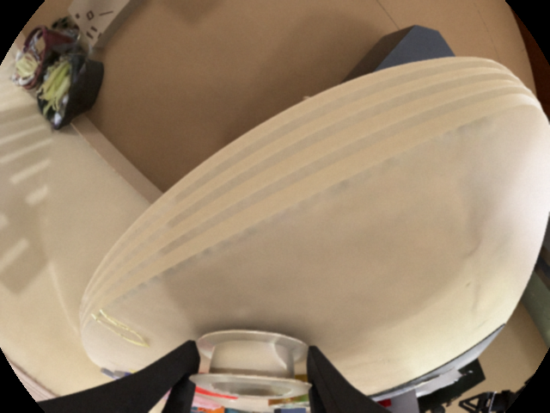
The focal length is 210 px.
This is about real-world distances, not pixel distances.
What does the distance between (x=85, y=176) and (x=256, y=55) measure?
0.75 meters

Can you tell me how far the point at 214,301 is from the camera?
0.219ft

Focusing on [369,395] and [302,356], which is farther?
[369,395]

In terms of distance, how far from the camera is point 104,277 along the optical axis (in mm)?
86

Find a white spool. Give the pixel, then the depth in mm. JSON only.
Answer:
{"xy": [253, 378], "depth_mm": 54}

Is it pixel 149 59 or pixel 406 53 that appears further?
pixel 149 59

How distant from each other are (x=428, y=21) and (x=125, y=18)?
47.73 inches

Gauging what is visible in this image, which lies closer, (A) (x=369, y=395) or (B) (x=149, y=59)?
(A) (x=369, y=395)

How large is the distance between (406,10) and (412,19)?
41mm

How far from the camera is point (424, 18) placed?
0.46 metres

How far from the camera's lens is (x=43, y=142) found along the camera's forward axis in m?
0.42

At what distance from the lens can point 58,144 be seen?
1.600 feet

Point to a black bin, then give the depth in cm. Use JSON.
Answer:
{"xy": [75, 94], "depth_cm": 45.3}

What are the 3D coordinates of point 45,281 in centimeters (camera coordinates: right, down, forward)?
(-58.7, 19.3, 29.0)

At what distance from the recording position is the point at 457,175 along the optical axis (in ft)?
0.14

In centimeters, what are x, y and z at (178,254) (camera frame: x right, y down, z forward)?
(-2.9, 1.5, 5.9)

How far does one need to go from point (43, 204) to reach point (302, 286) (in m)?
0.78

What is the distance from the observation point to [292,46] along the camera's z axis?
584mm

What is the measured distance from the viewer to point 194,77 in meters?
0.63
